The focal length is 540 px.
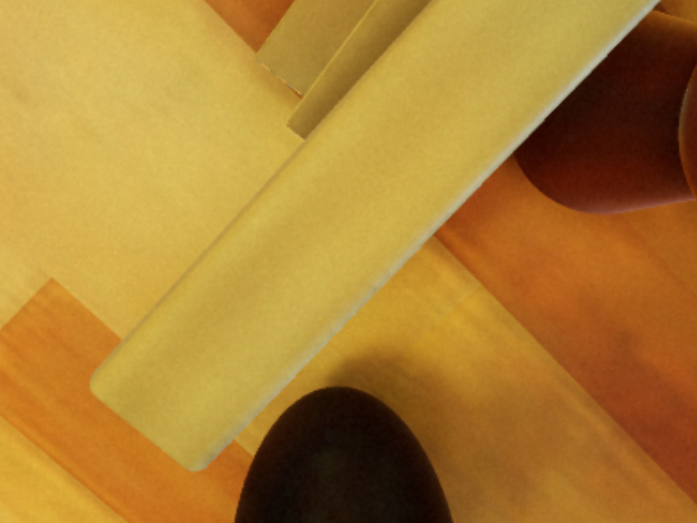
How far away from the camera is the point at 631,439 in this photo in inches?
4.56

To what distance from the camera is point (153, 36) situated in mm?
95

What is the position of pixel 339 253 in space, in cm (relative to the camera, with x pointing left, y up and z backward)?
(0.0, 0.1, -3.6)

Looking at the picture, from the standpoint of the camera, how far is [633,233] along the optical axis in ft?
0.336

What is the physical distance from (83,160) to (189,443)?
3.16 inches

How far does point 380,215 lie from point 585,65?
16 millimetres

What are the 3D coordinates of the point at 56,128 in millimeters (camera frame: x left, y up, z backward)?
(55, 26, -101)

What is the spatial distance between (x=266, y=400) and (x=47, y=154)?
0.087 metres

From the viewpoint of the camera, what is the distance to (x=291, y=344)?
3.8 centimetres

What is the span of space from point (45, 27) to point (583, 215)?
0.350ft

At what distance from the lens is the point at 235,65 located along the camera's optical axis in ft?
0.316

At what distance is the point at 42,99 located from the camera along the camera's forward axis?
10.0 centimetres

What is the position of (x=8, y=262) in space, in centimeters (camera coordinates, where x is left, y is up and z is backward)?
(6.6, 0.1, -11.0)

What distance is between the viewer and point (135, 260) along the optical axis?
109 mm

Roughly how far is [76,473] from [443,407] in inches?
3.08

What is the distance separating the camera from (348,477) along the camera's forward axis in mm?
84

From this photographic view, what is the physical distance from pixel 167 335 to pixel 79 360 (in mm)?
89

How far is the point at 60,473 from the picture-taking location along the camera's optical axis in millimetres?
124
